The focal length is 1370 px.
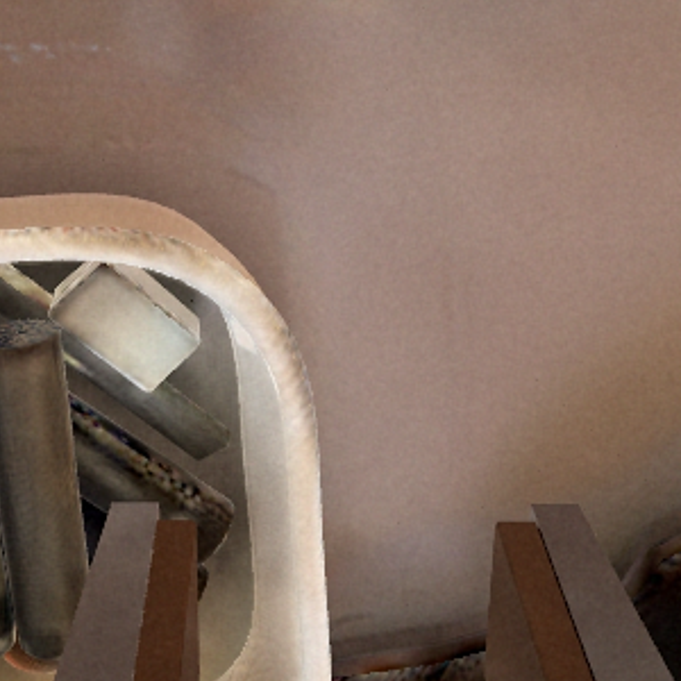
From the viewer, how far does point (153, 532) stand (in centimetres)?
10.4

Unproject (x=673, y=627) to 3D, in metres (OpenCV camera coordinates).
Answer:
(0.044, 0.038, 0.186)

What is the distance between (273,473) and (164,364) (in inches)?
0.80

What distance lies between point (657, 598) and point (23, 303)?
0.09m

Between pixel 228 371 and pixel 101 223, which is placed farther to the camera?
pixel 228 371

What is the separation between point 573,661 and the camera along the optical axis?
91 mm

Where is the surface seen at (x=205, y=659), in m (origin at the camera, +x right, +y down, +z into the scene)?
(-0.019, 0.044, 0.190)

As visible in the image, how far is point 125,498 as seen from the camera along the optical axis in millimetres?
172

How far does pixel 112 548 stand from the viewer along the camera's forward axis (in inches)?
3.99

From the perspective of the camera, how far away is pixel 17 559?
0.542ft

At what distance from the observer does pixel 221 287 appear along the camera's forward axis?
132 mm

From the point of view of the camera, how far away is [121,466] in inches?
6.76

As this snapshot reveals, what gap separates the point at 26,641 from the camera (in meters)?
0.17

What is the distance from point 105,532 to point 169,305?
0.06m

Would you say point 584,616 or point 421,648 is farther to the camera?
point 421,648

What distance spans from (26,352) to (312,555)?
0.04m

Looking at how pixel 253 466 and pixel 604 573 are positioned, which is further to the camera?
pixel 253 466
